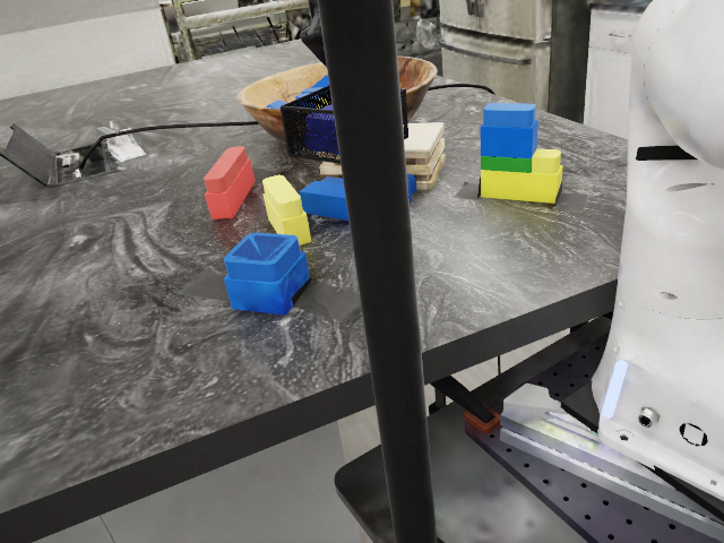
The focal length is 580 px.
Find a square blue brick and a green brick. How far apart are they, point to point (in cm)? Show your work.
Square blue brick: at (277, 258), depth ≈ 56.7 cm
Green brick: at (508, 162), depth ≈ 72.2 cm
Difference across the image ≈ 29.0 cm
Depth difference = 72.2 - 56.7 = 15.5 cm
Distance = √(difference across the image² + depth difference²) = √(29.0² + 15.5²) = 32.9 cm
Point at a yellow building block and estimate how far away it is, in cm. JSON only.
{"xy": [282, 205], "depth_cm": 68.2}
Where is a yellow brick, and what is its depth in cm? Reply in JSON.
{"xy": [497, 181], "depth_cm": 74.2}
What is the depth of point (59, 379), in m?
0.542
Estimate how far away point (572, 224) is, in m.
0.675
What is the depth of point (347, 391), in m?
0.498
